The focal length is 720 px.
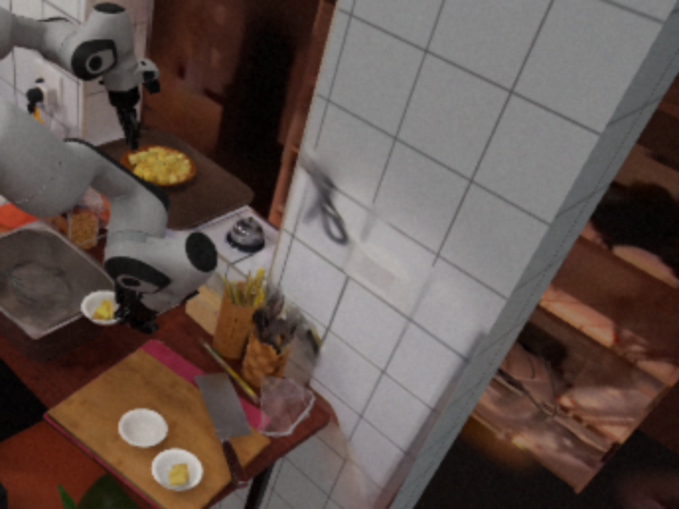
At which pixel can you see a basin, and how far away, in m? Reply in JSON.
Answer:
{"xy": [66, 267], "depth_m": 1.617}

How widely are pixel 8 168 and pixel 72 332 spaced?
0.66m

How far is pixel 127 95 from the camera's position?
168.5cm

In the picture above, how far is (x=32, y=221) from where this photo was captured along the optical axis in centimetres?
162.0

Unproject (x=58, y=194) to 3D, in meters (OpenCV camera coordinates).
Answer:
(-0.372, -0.083, 0.929)

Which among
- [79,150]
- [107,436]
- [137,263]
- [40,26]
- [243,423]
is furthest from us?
[40,26]

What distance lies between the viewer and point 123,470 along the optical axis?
1281 millimetres

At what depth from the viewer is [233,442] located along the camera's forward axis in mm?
1411

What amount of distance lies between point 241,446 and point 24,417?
1.06 meters

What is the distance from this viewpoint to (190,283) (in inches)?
45.61

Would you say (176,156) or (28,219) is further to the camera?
(176,156)

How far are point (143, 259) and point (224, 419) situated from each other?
48.3 centimetres

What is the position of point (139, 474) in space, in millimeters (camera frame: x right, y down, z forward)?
(-374, 415, 1284)

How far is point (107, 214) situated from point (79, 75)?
40.6cm

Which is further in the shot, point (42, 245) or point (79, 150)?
point (42, 245)

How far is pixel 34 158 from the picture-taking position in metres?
0.88

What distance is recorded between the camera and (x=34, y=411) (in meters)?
2.12

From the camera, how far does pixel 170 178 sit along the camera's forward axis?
1.81 metres
